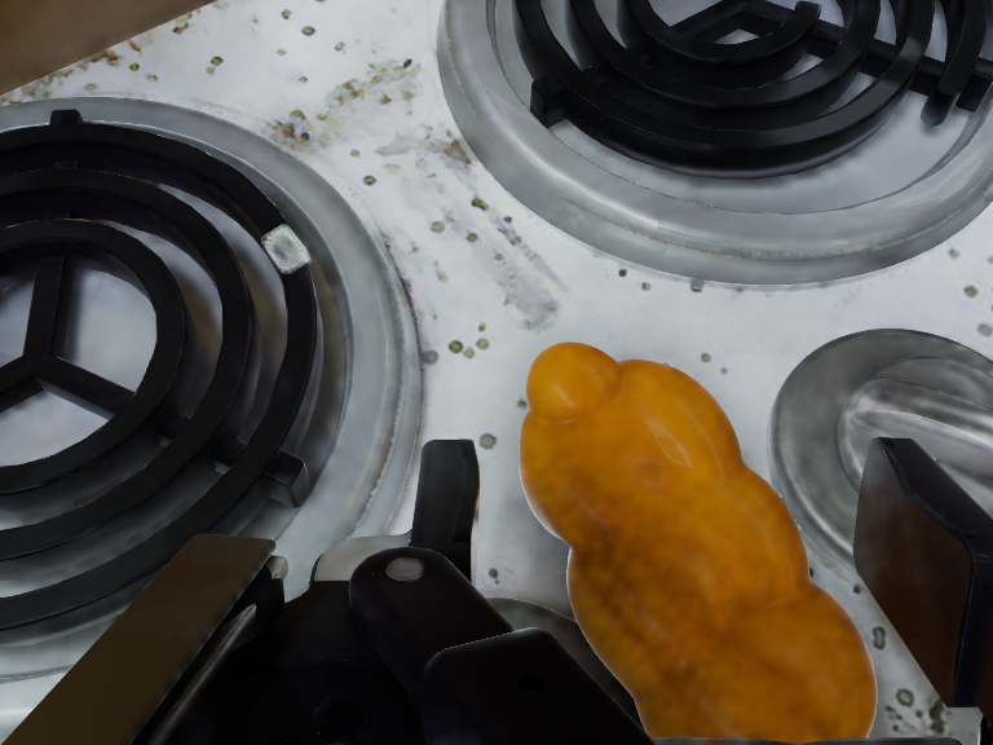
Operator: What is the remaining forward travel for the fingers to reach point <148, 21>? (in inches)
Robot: 4.4in
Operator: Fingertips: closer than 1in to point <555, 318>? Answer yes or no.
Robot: No
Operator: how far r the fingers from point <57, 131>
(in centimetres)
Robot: 13.7cm
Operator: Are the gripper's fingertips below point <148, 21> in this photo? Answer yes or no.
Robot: Yes
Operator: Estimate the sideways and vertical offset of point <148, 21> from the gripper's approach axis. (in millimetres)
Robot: Left 104mm / up 65mm
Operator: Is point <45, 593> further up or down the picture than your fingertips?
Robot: Down
